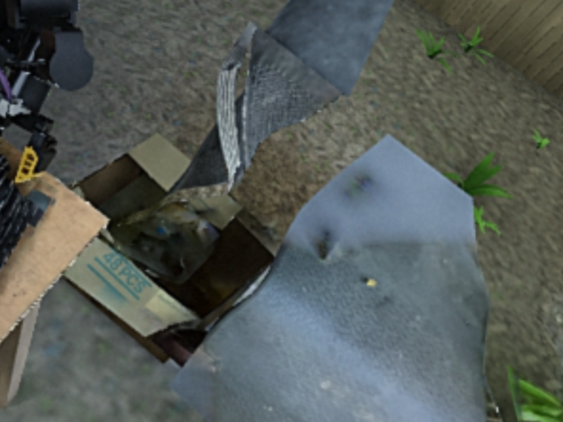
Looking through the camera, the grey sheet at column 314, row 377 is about 1.27 m away.
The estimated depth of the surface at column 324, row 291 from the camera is 1.29 m.
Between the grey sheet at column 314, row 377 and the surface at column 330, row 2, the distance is 0.79 m.
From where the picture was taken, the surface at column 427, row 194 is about 1.73 m away.
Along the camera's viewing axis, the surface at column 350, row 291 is 1.32 m out.
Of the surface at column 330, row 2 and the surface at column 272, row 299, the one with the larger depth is the surface at column 272, row 299.
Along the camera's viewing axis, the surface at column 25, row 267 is 0.70 m out.
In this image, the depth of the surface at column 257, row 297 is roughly 1.24 m.
